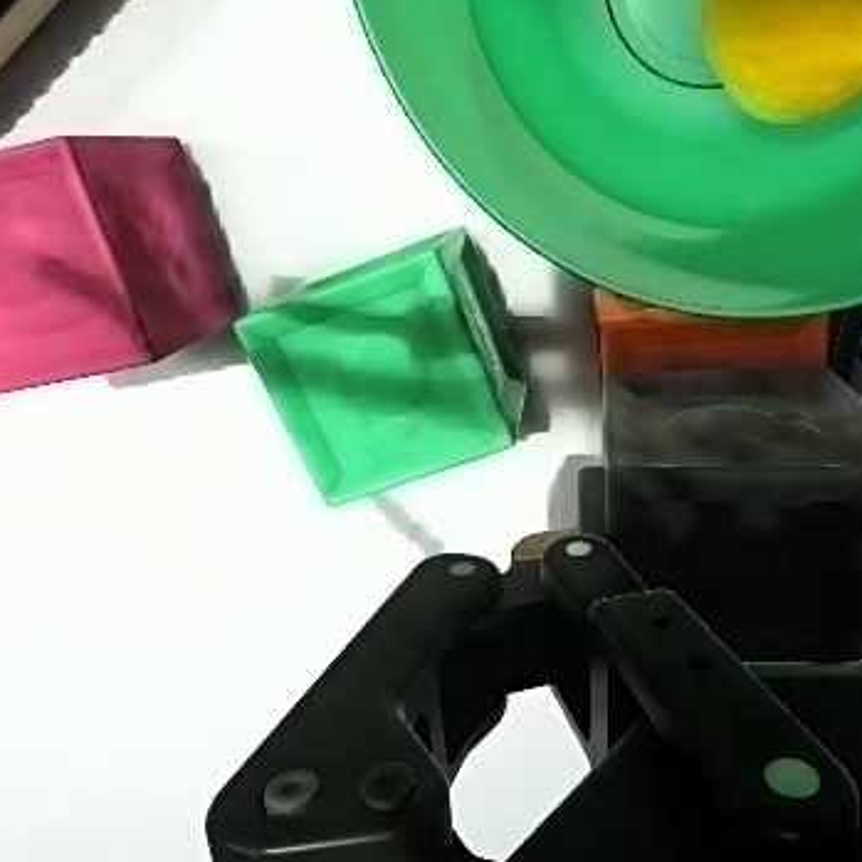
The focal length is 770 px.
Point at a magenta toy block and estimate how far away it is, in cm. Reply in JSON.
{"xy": [53, 248], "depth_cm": 18.4}
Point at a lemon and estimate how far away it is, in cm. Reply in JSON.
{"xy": [801, 45], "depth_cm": 16.8}
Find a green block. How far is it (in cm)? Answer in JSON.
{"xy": [411, 364], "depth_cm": 19.3}
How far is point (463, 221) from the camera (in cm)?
22.9
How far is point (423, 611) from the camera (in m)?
0.108
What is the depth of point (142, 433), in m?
0.257
